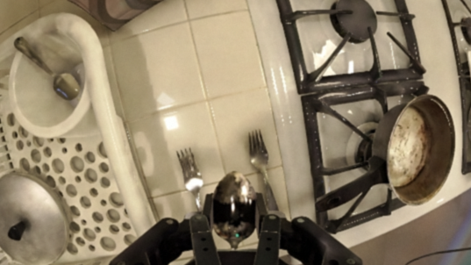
The forward distance from the fingertips along the approach axis to the burner grate at pixel [319, 171] is 0.131m.
Compared with the fingertips, the silver pot lid at pixel [12, 215] sits off to the side by 0.325m to the left.
The gap from the gripper tips to the white dish rack at pixel [28, 100] is around 0.249m.
Seen from the hand camera, aiming at the silver pot lid at pixel [12, 215] calls for a shift down.
The end effector reaches the cooking pot at pixel [414, 145] with its fingertips after moving 0.302m to the right, 0.020m up and 0.134m forward.
To be in line with the burner grate at pixel [319, 171], the fingertips should slide 0.126m to the right.
